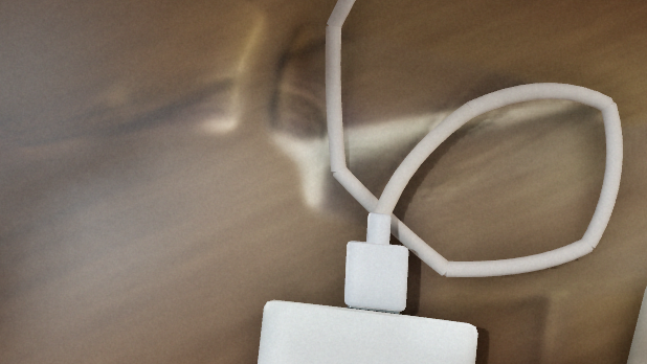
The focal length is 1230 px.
Checking: how far is the spot at (x=416, y=321) from my camera right now in cm?
Maybe 28.1cm.
Report the depth value at the white charging cable at (x=606, y=103). Use cm.
The white charging cable at (x=606, y=103) sits about 30.1cm away.
Where along the depth axis is the spot at (x=262, y=346), counting from the camera in cm?
28.3cm, roughly.
Has the white usb plug at (x=381, y=286) got more than 16cm of space between it and the camera? Reply YES or NO.
YES
Tell me how far it is between the white usb plug at (x=381, y=286) and the white charging cable at (x=606, y=103). Use cm.
approx 7.2cm
Camera-to-spot at (x=497, y=104) range in cm?
The spot at (x=497, y=104) sits about 29.9cm away.
